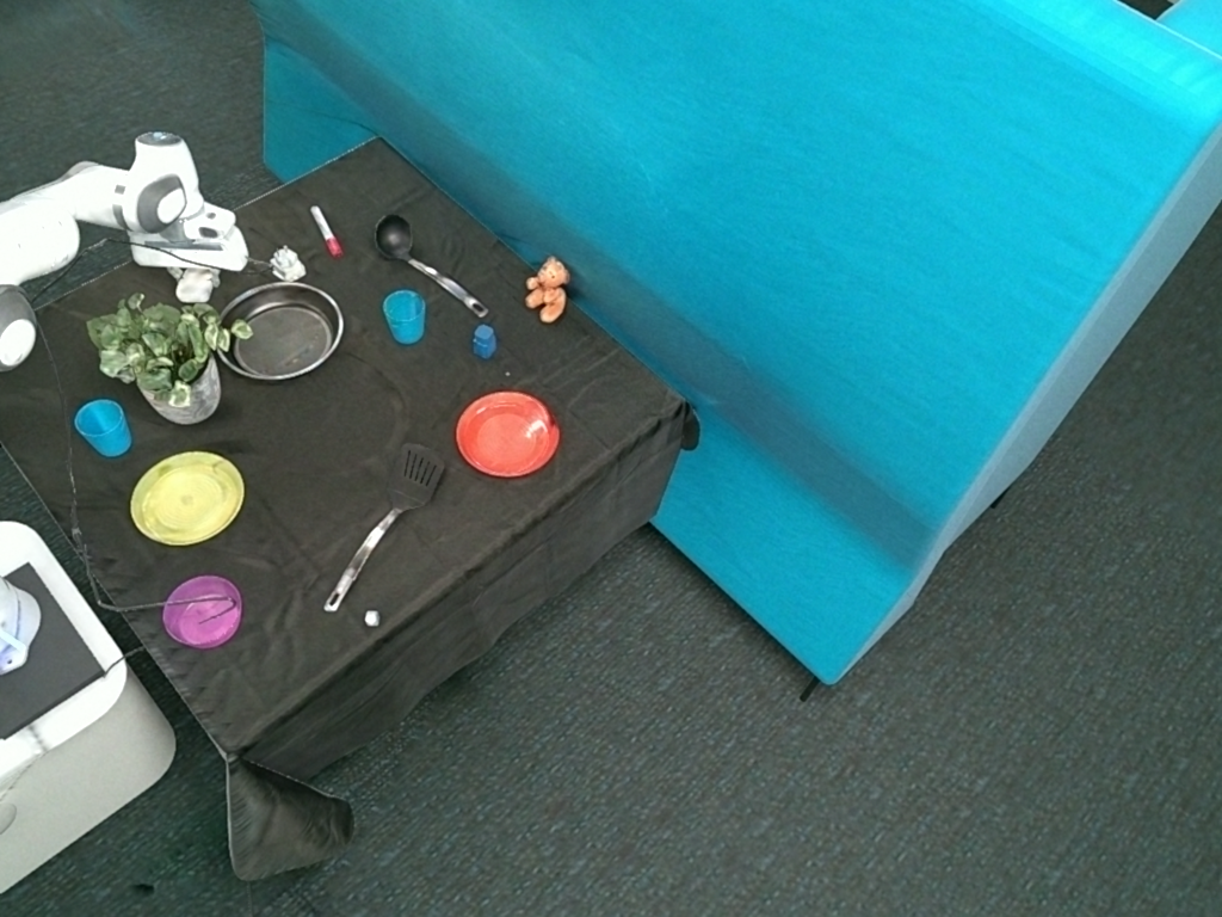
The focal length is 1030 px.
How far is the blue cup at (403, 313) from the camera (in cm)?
195.9
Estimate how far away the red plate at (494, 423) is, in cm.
186.6
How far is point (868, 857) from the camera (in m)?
2.068
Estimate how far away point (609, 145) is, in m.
1.599
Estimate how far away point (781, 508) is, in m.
1.949
